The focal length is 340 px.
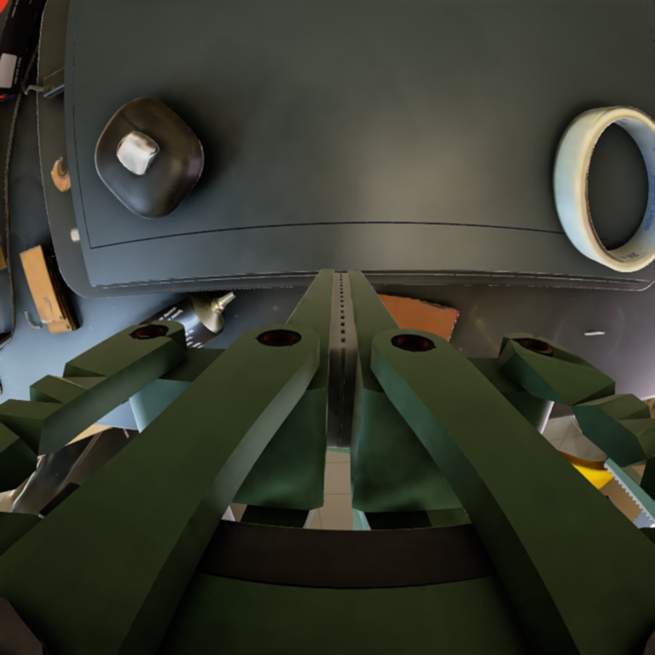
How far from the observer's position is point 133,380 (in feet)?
0.118

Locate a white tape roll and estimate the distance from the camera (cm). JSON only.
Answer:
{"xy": [575, 158], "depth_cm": 11.1}

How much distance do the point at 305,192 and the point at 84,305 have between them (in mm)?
213

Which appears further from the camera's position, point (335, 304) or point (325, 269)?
point (325, 269)

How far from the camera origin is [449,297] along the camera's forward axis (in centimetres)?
21.5

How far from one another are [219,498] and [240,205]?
0.149 metres

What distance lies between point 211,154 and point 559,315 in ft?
0.842

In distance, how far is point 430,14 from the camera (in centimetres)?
10.1

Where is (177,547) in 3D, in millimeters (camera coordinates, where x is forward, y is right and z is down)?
(15, -9, 13)

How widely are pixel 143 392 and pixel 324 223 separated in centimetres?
12.6

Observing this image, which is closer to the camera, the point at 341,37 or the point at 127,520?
the point at 127,520

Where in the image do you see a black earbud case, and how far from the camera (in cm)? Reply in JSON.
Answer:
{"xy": [161, 165], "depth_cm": 11.8}

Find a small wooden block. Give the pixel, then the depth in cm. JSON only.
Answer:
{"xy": [37, 269], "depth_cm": 19.9}

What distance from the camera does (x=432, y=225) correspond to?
5.86 inches

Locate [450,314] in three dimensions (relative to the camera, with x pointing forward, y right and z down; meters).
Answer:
(0.212, 0.082, -0.009)

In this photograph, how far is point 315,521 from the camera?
1.641m

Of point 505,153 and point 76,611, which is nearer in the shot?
point 76,611

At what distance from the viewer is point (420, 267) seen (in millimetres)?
158

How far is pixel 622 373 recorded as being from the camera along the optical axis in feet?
0.785

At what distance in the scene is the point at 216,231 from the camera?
6.07 inches
